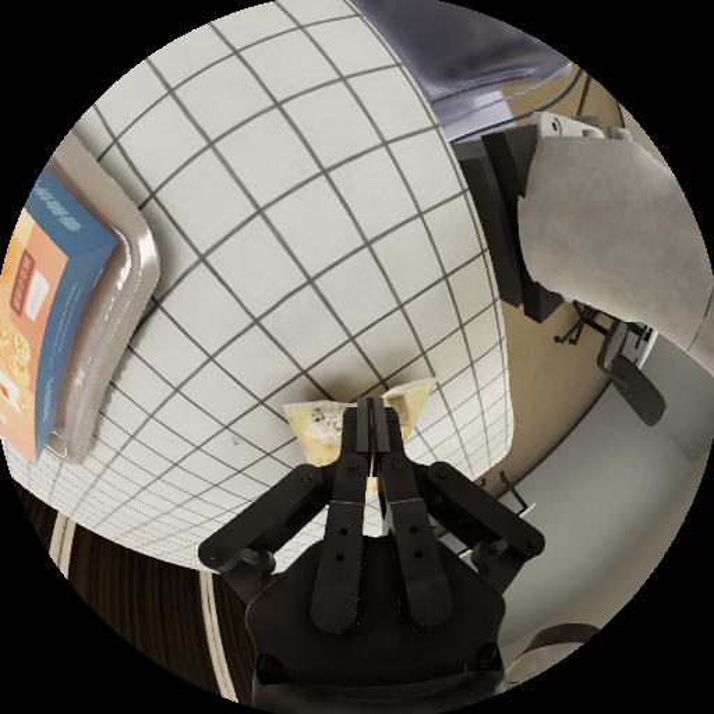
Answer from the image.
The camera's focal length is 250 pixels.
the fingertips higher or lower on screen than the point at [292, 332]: Lower.
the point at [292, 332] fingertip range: 0.067 metres.
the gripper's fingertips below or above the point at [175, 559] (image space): Above.
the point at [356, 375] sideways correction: 0.007 metres left.
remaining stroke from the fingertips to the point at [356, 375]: 0.051 metres.
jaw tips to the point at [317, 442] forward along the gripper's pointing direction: 0.011 metres.
